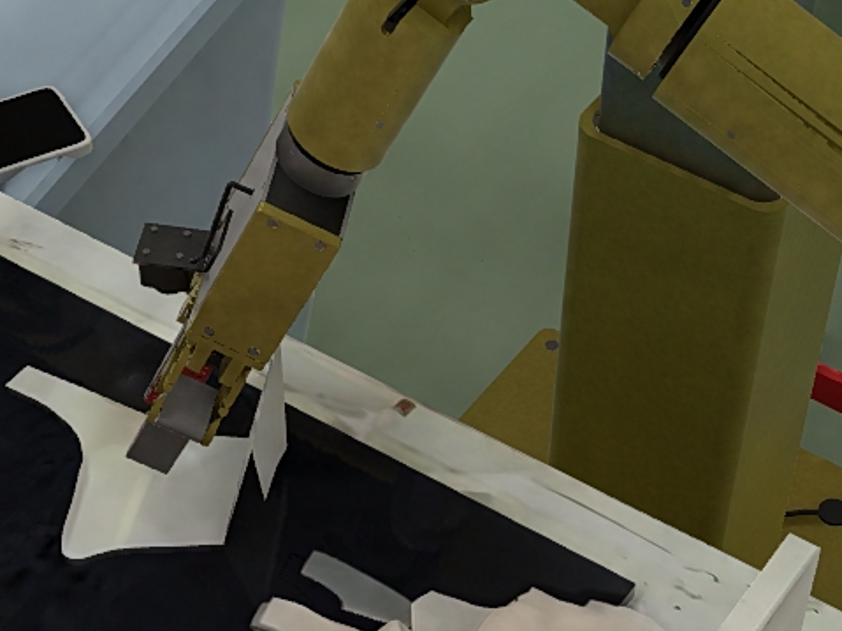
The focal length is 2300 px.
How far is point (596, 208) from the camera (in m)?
1.424
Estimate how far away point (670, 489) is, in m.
1.567
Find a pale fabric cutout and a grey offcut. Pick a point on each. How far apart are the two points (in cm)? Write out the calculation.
Pale fabric cutout: at (187, 493), depth ≈ 121.7 cm
Grey offcut: at (334, 577), depth ≈ 118.7 cm
Offset in the image plane ≈ 9.2 cm
Depth offset = 121.7 - 118.7 = 3.0 cm
Distance = sqrt(offset in the image plane^2 + depth offset^2) = sqrt(9.2^2 + 3.0^2) = 9.7 cm
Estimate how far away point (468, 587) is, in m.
1.190
